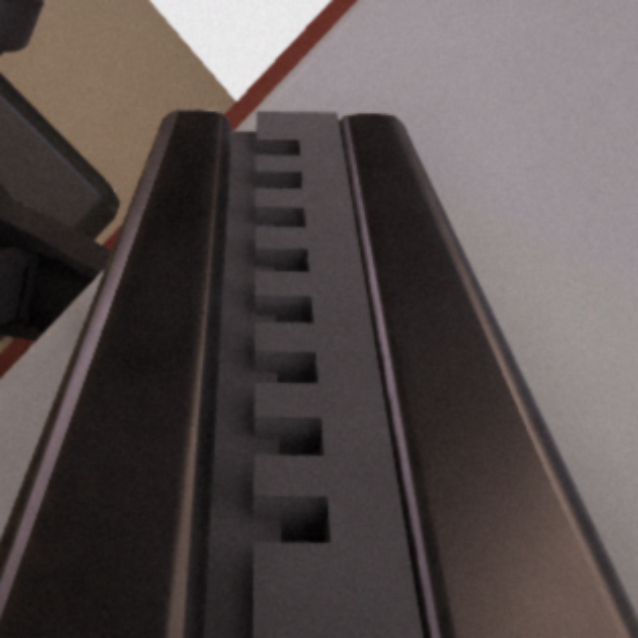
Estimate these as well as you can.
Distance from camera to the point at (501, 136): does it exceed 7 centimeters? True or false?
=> true
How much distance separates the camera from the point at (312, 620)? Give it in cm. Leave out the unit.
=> 3.3
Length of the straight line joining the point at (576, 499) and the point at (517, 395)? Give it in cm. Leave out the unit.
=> 0.5
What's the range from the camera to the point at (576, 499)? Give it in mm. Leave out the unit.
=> 38
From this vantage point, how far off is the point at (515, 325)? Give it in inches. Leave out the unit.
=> 3.1
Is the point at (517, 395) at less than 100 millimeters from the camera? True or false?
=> true
